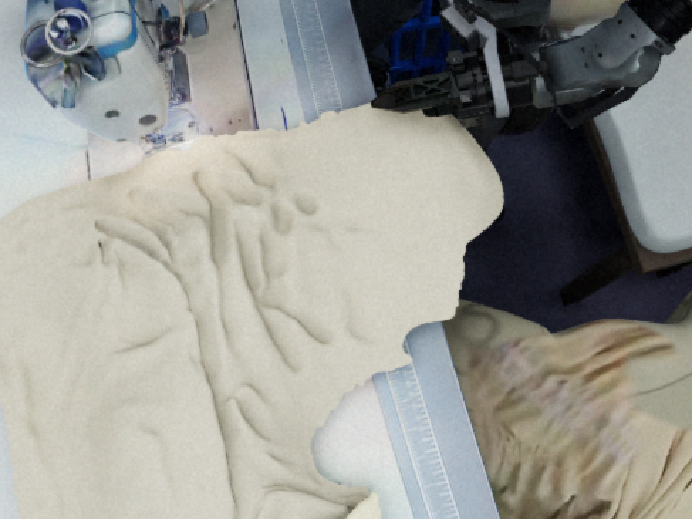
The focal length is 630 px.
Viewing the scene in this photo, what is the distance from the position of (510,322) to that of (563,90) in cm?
33.8

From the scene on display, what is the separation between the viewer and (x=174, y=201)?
21.86 inches

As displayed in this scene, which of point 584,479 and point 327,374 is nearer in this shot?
point 327,374

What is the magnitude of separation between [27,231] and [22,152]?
9.2 cm

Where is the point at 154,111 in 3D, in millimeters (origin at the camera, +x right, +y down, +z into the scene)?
(-160, -121, 500)

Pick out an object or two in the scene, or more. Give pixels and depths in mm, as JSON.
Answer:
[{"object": "bench", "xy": [630, 258], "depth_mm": 940}]

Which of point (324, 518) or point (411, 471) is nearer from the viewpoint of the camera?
point (324, 518)

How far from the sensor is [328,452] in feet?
1.727

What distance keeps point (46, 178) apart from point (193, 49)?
199 mm

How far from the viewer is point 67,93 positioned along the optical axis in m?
0.422

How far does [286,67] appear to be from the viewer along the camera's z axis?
62.1 centimetres

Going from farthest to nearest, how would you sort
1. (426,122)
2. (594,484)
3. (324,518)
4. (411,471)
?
(594,484), (426,122), (411,471), (324,518)

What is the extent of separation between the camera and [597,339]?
735 millimetres

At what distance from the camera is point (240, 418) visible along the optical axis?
1.535 ft

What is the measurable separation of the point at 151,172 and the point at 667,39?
47.0cm

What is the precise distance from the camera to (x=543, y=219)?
53.27 inches

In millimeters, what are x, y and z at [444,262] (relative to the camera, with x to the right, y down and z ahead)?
(84, 2, 539)

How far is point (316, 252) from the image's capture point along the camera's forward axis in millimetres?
540
